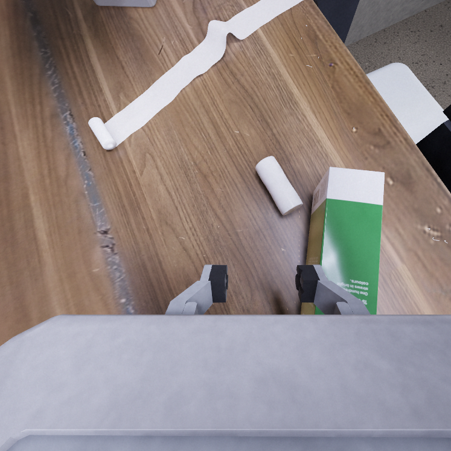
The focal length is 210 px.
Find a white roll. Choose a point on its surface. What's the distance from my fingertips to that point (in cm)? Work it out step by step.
Where the fingertips would meet: at (262, 272), depth ~ 14.1 cm
White roll: at (271, 168), depth ~ 27.8 cm
Forward = object depth - fingertip depth = 27.8 - 14.1 = 13.7 cm
Right of the fingertips ~ 2.1 cm
Down from the fingertips ~ -10.7 cm
Distance = sqrt(forward**2 + right**2 + down**2) = sqrt(13.7**2 + 2.1**2 + (-10.7)**2) = 17.5 cm
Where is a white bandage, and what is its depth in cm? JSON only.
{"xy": [261, 12], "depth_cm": 36.3}
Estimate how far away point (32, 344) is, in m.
0.08
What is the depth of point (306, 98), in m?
0.33
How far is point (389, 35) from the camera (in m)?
1.32
